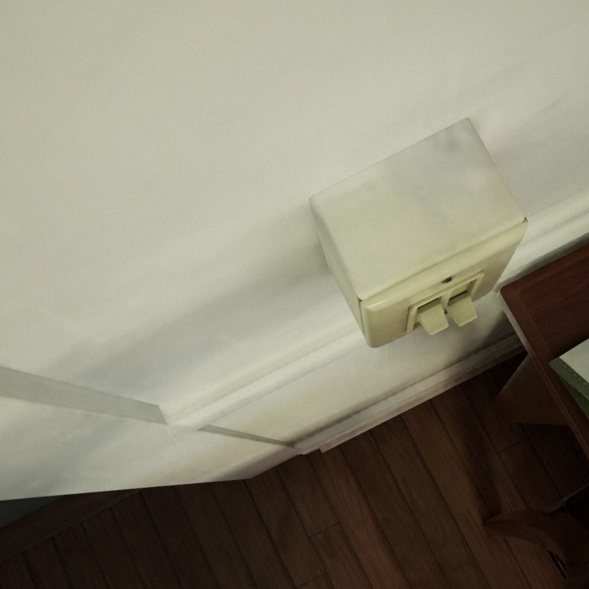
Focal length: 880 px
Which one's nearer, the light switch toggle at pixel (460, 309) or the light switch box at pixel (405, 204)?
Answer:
The light switch box.
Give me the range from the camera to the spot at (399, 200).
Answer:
About 33.2 cm from the camera.
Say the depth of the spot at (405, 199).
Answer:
Estimated at 33.2 cm.
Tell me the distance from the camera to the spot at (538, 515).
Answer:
Approximately 109.1 cm.
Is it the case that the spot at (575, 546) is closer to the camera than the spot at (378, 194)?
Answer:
no
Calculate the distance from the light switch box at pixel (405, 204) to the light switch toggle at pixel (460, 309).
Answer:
About 7.6 cm apart.
